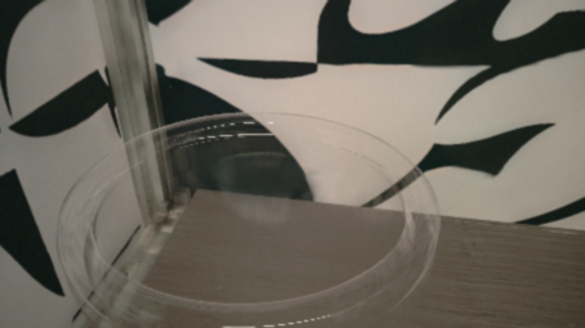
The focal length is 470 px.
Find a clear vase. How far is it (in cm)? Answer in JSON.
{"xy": [192, 292], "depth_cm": 13.2}
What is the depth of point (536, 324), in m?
0.311
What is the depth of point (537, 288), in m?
0.338
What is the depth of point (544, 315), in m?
0.317
